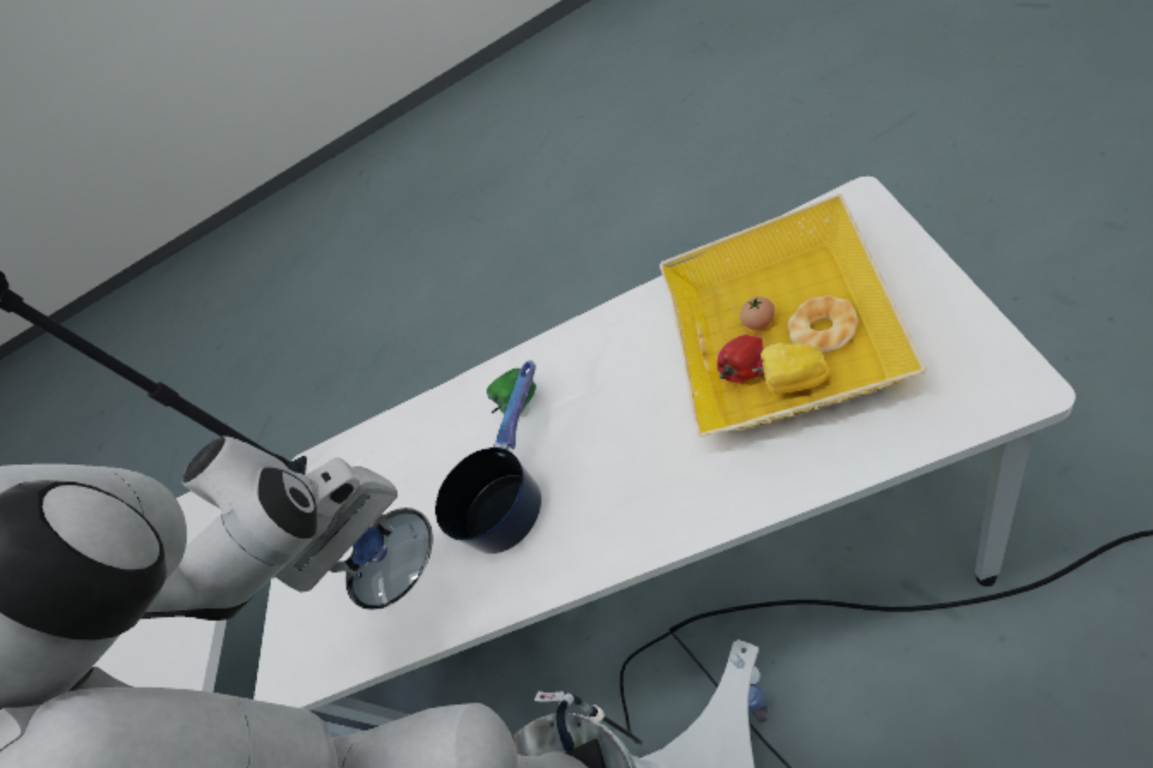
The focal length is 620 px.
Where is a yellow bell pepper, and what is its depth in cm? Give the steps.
Position in the image: (787, 362)
Opposite edges: (764, 371), (823, 360)
Apparent size = √((823 − 764)² + (371 − 360)²) = 60 px
Physical size ≈ 8.9 cm
Depth = focal length × physical size ÷ apparent size = 620 × 8.9 ÷ 60 = 92.0 cm
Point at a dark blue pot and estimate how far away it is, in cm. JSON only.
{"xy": [497, 513], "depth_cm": 111.4}
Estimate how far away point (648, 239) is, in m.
2.550
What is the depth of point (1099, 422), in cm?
149.1
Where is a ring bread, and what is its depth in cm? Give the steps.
Position in the image: (835, 340)
Opposite edges: (793, 314), (854, 332)
Apparent size = √((854 − 793)² + (332 − 314)²) = 64 px
Physical size ≈ 10.4 cm
Depth = focal length × physical size ÷ apparent size = 620 × 10.4 ÷ 64 = 100.8 cm
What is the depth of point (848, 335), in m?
0.979
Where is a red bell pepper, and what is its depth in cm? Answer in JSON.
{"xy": [744, 360], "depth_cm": 98.3}
